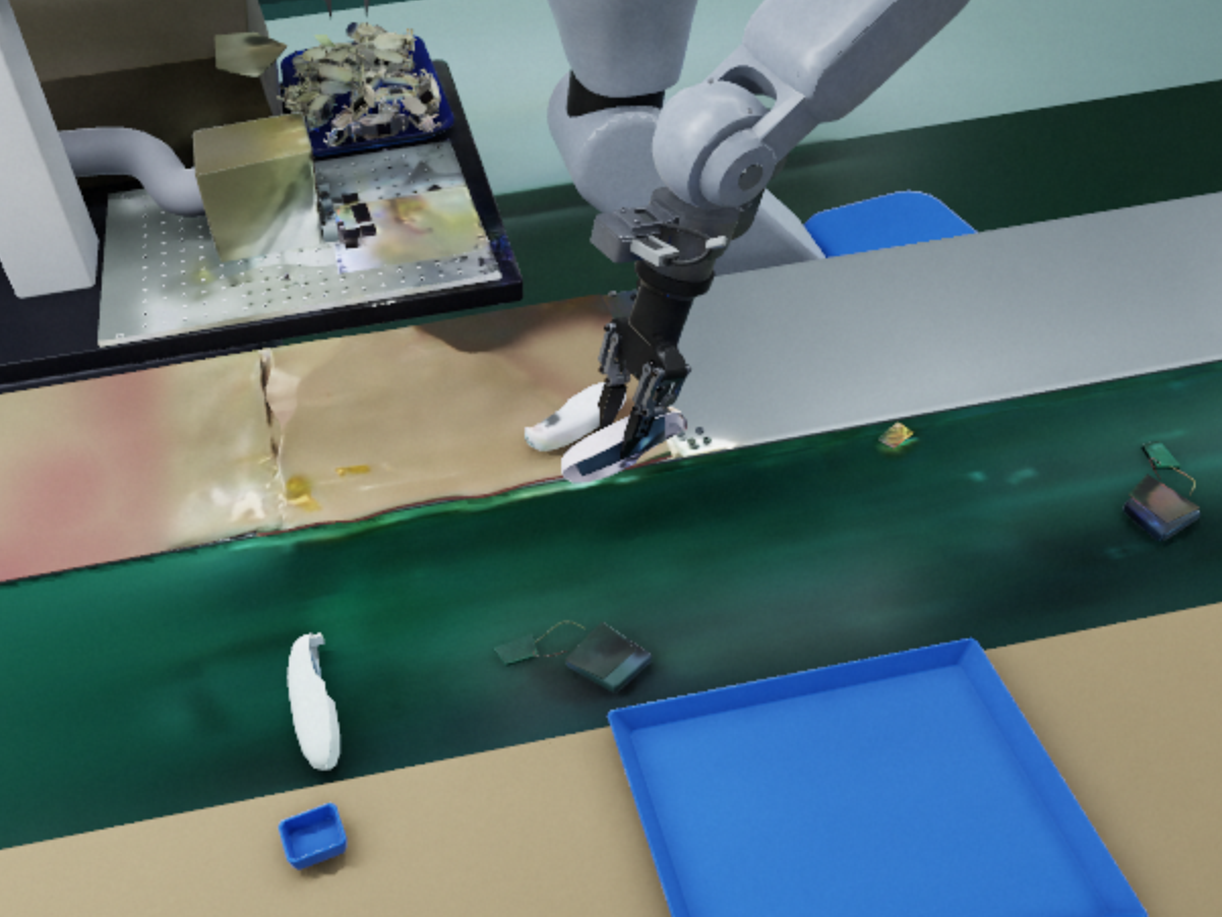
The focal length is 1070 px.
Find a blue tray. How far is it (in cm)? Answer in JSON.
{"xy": [920, 875], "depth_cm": 83.3}
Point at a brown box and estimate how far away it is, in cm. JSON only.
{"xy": [261, 177], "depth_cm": 132.5}
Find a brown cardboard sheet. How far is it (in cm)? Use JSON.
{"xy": [175, 468], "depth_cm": 118.7}
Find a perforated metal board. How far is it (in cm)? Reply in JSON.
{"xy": [446, 245], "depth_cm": 138.9}
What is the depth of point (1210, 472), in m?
1.11
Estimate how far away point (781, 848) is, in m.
0.85
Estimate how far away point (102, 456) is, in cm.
120.8
